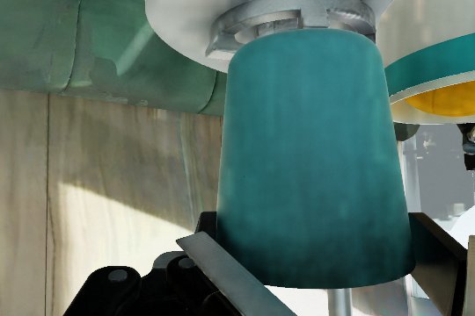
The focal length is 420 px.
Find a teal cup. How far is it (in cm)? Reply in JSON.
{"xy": [304, 108], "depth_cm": 13.2}
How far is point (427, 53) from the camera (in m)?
0.193
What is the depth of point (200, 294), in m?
0.101
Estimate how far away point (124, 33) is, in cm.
192.0
